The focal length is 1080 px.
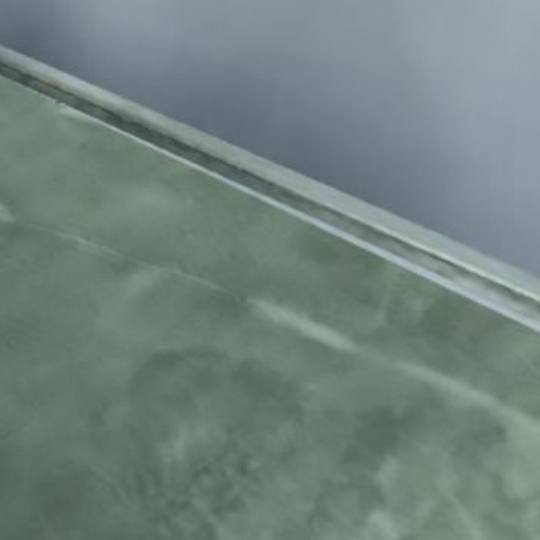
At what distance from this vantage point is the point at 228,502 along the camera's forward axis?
220 millimetres

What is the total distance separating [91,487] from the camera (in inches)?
8.80

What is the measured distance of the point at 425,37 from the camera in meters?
0.34

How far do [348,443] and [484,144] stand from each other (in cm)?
14.2

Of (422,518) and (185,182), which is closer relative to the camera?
(422,518)

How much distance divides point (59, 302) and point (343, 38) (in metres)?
0.15

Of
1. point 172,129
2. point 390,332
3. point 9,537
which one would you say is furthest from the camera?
point 172,129

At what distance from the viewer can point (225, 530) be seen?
214mm

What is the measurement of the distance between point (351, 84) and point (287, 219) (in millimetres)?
80

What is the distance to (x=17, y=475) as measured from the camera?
0.23m

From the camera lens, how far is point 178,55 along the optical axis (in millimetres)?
426

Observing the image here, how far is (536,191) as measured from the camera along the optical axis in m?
0.34

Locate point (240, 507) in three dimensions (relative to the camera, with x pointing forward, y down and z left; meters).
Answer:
(0.219, 0.048, 0.006)

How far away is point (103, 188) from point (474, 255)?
0.11 m

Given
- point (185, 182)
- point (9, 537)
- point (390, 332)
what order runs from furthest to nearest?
point (185, 182), point (390, 332), point (9, 537)

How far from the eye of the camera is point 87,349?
10.28 inches

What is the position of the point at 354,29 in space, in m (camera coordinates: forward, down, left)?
(0.359, -0.080, -0.028)

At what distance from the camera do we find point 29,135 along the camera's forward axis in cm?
35.4

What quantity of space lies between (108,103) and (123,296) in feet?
0.50

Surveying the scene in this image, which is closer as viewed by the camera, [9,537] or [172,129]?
[9,537]

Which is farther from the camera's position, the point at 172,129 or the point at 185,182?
the point at 172,129

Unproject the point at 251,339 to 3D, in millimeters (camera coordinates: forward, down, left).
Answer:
(265, 17, 5)

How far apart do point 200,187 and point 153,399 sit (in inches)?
3.82
